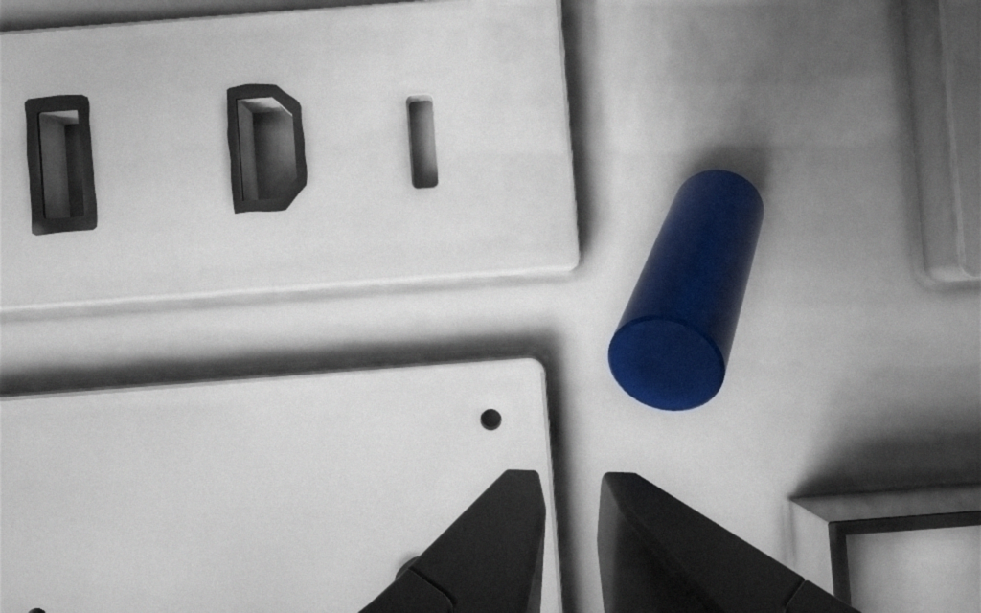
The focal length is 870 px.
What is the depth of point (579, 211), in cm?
16.4
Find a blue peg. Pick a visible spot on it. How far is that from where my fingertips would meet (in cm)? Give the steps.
Where the fingertips would meet: pixel (566, 512), depth ≈ 10.9 cm
Blue peg: pixel (705, 284), depth ≈ 12.4 cm
Forward = object depth - fingertip depth = 12.4 - 10.9 = 1.5 cm
Right of the fingertips ≈ 2.1 cm
Down from the fingertips ≈ -2.9 cm
Straight-line distance = √(forward² + right² + down²) = √(1.5² + 2.1² + (-2.9)²) = 3.9 cm
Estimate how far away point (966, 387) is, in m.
0.16
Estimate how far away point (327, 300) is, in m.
0.16
